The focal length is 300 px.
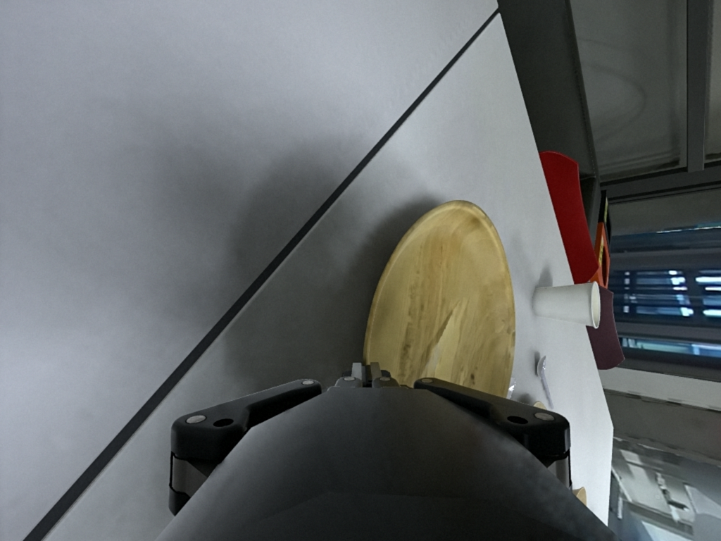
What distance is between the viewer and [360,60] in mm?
252

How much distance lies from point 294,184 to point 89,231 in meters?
0.11

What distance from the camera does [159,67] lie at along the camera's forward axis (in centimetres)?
15.1

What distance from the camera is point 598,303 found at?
20.79 inches

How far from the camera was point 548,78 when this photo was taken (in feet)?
4.52

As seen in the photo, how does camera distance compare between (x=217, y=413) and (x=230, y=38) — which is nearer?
(x=217, y=413)

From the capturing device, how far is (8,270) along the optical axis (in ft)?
0.38

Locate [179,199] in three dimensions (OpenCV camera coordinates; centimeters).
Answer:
(-9.2, -3.6, 15.5)

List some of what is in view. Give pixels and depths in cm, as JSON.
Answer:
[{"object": "white cup", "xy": [546, 299], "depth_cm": 52.8}]

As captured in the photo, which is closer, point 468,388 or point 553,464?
point 553,464

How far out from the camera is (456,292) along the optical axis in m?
0.30

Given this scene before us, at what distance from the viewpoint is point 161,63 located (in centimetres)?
15.2

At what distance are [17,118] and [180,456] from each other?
14.1 centimetres

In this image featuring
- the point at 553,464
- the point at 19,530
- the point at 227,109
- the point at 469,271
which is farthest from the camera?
the point at 469,271

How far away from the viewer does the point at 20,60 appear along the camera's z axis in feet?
0.39

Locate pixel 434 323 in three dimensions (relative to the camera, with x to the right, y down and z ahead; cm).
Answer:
(6.6, 4.7, 27.0)

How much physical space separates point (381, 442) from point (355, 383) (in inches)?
4.00

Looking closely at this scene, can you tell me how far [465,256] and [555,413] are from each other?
0.753 feet
